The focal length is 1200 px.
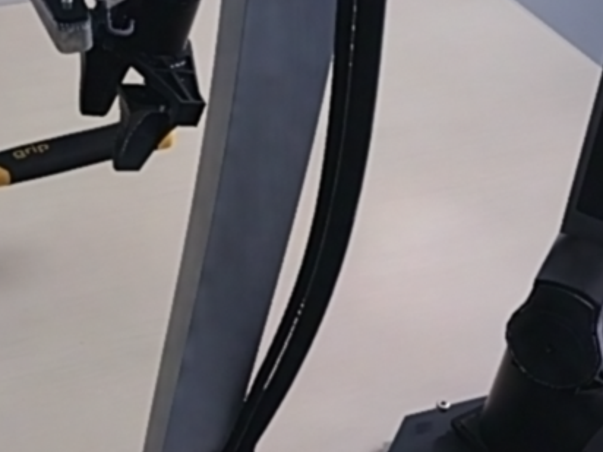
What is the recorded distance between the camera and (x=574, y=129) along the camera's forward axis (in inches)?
48.98

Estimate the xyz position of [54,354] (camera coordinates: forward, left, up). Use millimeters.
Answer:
(880, 183, -95)

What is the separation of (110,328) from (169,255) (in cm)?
10.4

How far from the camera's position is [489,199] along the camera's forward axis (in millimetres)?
1124

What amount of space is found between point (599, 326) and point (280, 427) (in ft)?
0.828

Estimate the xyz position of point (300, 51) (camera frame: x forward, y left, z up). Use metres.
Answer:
(0.437, 0.001, 0.061)

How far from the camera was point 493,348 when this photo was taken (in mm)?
960

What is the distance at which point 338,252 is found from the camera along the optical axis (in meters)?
0.464

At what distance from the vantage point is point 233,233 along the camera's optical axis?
1.562 ft

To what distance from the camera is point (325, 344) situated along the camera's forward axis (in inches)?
36.78

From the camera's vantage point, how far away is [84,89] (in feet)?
2.899

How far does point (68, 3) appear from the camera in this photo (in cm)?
74.6

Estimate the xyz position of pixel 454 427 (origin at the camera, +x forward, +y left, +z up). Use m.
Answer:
(0.836, -0.106, -0.141)

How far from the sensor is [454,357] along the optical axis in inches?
37.19
